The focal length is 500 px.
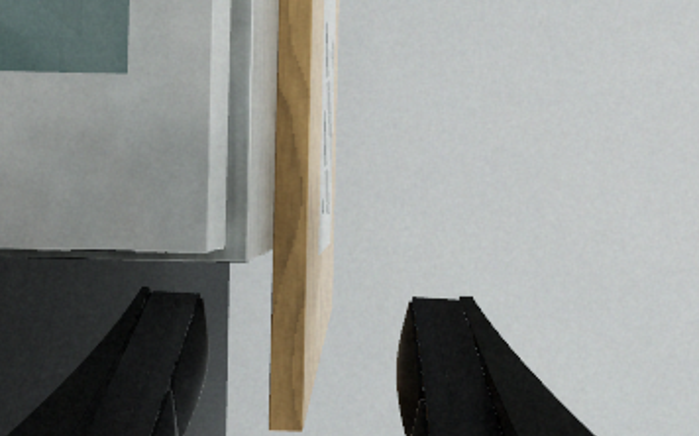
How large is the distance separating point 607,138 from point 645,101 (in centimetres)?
4.7

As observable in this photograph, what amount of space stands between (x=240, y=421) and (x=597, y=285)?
0.344 meters

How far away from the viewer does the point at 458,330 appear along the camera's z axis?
0.295 feet

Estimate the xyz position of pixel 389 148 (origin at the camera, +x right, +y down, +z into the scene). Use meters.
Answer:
(0.036, -0.063, 0.448)

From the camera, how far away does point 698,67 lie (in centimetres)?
44.3

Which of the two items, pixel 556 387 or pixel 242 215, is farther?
pixel 556 387

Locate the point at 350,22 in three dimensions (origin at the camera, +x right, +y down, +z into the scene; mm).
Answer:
(1, -175, 445)

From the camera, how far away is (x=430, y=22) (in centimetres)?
44.4

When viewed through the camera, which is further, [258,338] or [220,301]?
[258,338]

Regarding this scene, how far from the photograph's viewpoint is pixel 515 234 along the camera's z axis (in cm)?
45.0

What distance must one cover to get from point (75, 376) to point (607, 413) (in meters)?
0.488

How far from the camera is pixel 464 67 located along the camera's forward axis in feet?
1.461

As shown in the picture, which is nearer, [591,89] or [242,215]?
[242,215]

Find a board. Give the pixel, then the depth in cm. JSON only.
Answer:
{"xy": [311, 2], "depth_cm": 8.8}

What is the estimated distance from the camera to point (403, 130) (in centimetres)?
44.8

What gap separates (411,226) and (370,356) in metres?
0.122

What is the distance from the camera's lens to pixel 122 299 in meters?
0.245

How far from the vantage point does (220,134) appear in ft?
0.209
